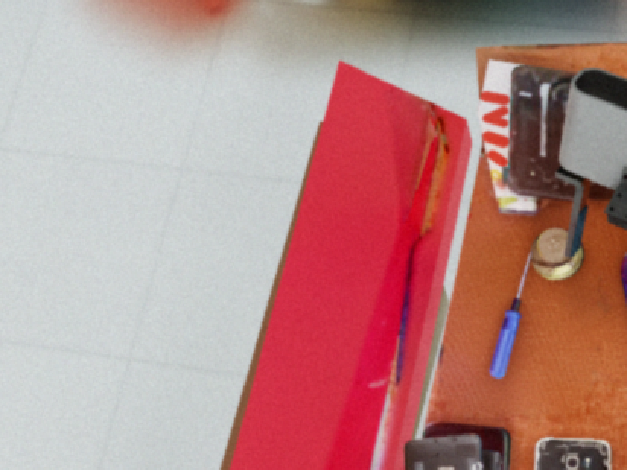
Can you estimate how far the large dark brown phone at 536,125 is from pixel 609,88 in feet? About 0.8 feet
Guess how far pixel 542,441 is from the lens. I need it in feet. About 5.2 feet
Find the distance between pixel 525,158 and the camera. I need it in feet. About 5.5 feet
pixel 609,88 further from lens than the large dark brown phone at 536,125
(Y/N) N
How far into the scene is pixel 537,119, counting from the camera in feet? About 5.6 feet
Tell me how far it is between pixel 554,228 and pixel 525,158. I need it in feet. About 0.3 feet
